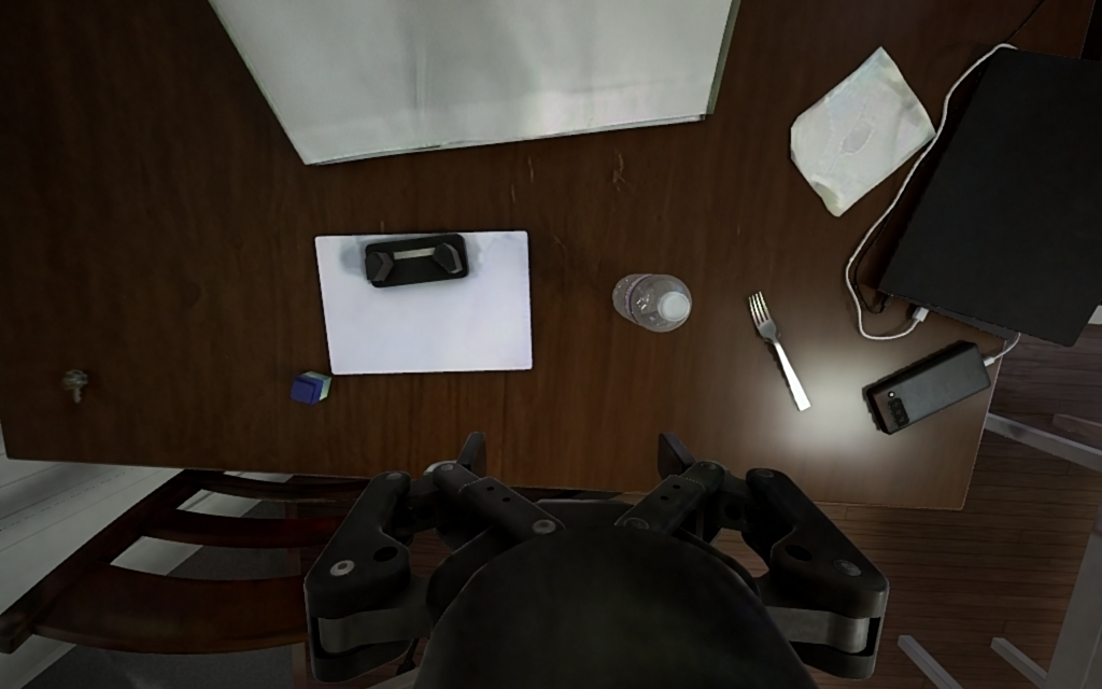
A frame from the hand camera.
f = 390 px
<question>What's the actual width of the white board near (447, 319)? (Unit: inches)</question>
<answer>7.8 inches</answer>
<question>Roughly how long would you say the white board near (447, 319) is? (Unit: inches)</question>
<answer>11.8 inches</answer>
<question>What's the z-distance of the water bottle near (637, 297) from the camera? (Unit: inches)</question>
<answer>16.5 inches</answer>
